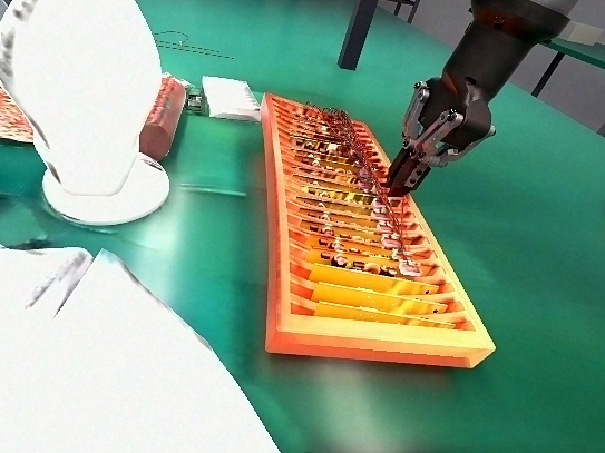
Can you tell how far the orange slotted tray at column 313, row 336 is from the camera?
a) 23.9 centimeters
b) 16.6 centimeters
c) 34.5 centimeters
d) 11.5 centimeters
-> a)
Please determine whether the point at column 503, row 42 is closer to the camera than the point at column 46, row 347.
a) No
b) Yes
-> a)
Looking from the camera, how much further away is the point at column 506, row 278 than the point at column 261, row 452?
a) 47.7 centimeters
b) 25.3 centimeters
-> b)
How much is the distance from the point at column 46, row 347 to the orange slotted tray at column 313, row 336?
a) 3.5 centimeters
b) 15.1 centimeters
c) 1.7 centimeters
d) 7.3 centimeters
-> b)
